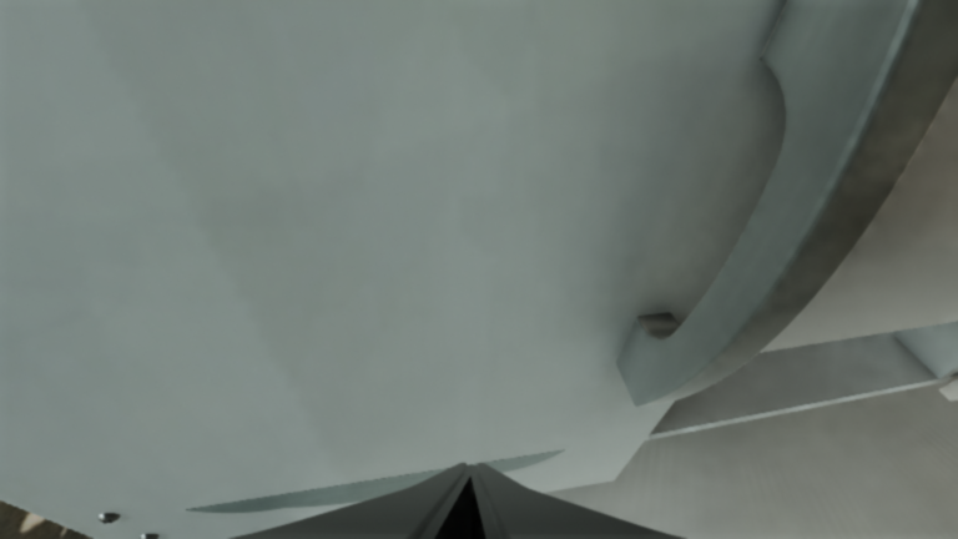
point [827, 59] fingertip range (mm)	94
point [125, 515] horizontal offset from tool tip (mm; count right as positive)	-141
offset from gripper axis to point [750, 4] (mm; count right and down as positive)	[45, -86]
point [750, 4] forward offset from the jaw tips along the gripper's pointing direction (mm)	16
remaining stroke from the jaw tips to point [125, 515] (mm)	59
